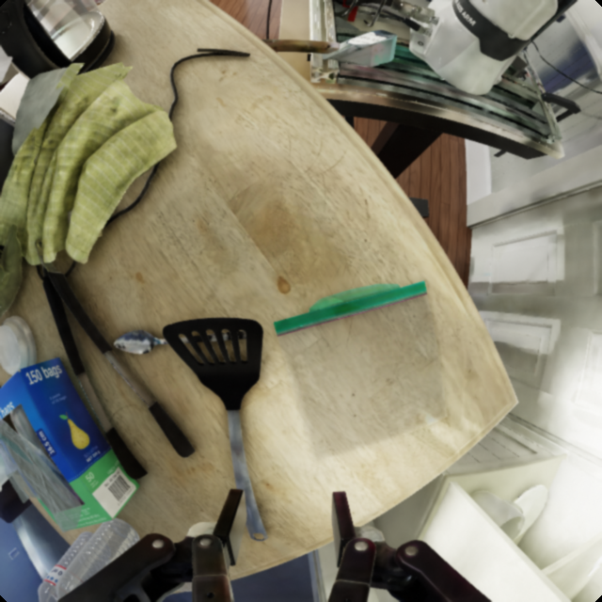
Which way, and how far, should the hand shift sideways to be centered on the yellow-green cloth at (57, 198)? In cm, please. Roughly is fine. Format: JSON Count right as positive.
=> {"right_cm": -26}
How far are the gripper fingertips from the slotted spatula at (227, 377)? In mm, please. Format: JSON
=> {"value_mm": 171}
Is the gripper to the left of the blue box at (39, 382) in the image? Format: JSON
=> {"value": false}
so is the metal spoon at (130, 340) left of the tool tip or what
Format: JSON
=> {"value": true}
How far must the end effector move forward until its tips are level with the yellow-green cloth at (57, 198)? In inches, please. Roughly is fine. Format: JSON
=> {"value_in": 4}
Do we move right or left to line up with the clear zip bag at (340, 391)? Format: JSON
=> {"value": "right"}
